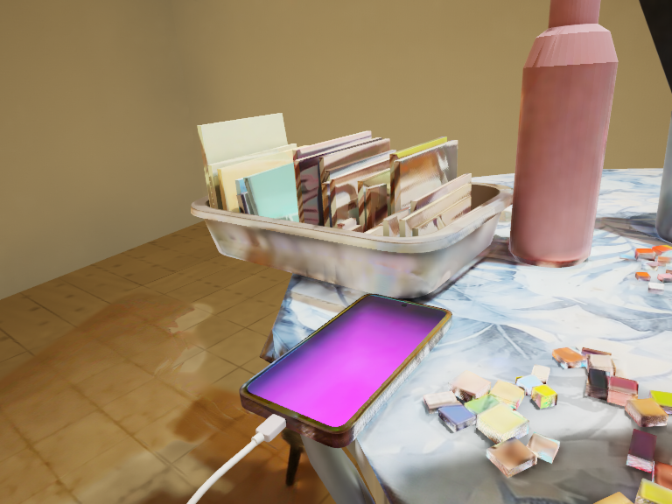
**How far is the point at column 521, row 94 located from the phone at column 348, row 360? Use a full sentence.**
Taking depth into account, the point at column 521, row 94 and the phone at column 348, row 360 are 30.6 cm apart.

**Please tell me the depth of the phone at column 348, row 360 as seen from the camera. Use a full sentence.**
The phone at column 348, row 360 appears at a camera distance of 32.2 cm.

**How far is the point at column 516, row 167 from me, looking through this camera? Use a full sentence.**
The camera sees the point at column 516, row 167 at a depth of 47.0 cm.

